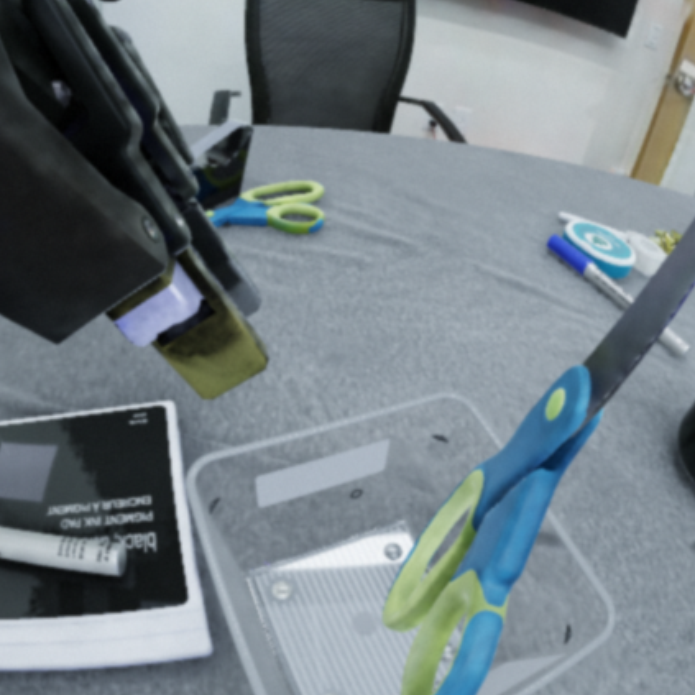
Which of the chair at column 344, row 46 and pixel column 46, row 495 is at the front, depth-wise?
Pixel column 46, row 495
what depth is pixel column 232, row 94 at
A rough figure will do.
108 cm
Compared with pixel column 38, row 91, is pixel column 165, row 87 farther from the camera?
Yes
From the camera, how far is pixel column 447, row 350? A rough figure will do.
31 cm
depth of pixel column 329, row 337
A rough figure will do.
30 cm
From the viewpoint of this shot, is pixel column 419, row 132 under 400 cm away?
Yes
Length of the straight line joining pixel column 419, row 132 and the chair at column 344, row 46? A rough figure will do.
75 cm
